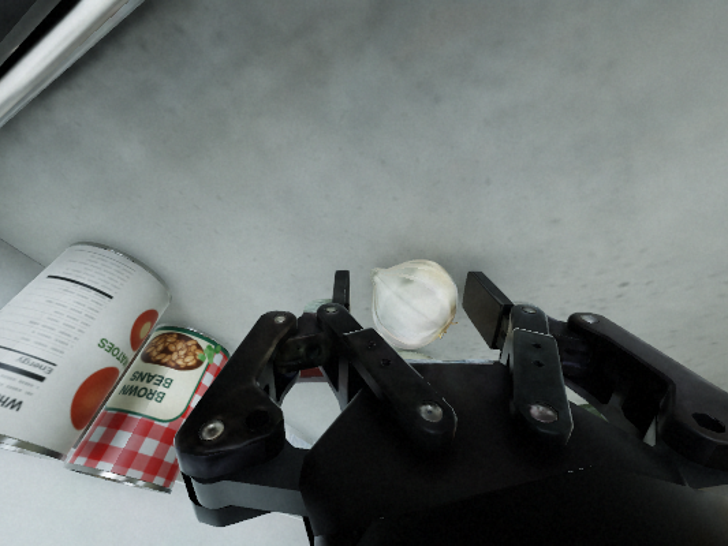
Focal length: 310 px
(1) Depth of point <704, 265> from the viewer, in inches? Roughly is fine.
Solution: I'd say 6 inches.
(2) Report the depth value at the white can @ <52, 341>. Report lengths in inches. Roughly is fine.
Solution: 6 inches or so.
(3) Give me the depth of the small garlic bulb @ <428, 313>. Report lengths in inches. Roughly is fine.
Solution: The depth is 6 inches.
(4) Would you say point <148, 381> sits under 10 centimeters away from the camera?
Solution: No.
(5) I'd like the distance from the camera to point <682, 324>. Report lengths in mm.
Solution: Depth: 180 millimeters.
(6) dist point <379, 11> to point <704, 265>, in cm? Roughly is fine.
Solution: Just about 17 centimeters.
